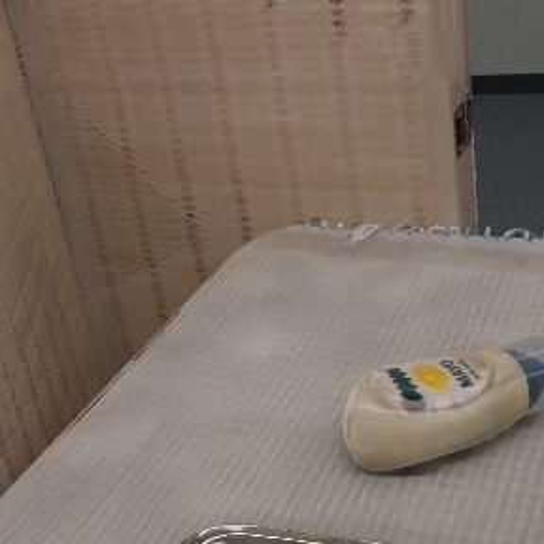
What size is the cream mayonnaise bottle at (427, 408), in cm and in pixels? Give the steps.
Real size: about 12.1 cm
Edges: (343, 429), (526, 384)
Apparent size = sqrt((526 - 343)^2 + (429 - 384)^2) = 188 px
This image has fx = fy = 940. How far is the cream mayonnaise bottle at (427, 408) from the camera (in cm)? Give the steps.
Distance from the camera = focal length * real size / apparent size = 940 * 12.1 / 188 = 60.5 cm
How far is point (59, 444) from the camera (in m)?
0.660
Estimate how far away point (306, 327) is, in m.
0.762
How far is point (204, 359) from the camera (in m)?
0.739
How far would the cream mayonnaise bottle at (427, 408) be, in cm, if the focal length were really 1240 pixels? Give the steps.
Distance from the camera = focal length * real size / apparent size = 1240 * 12.1 / 188 = 79.8 cm
